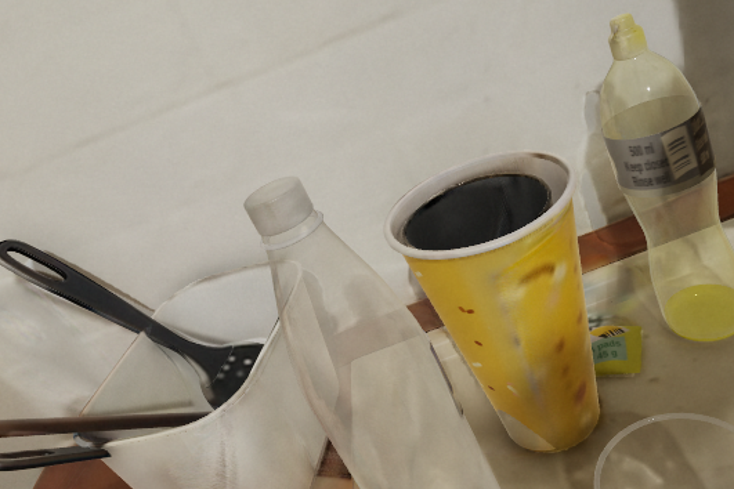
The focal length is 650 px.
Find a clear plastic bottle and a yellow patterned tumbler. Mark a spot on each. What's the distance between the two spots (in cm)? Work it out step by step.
Clear plastic bottle: at (390, 394), depth ≈ 30.4 cm
Yellow patterned tumbler: at (507, 297), depth ≈ 35.4 cm
Difference in the image plane ≈ 7.3 cm
Depth difference = 35.4 - 30.4 = 5.0 cm
Distance = √(difference in the image plane² + depth difference²) = √(7.3² + 5.0²) = 8.8 cm
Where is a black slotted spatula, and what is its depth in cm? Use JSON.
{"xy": [223, 370], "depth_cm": 51.9}
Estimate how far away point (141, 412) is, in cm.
47.4
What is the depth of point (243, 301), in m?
0.552
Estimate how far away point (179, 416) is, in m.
0.466
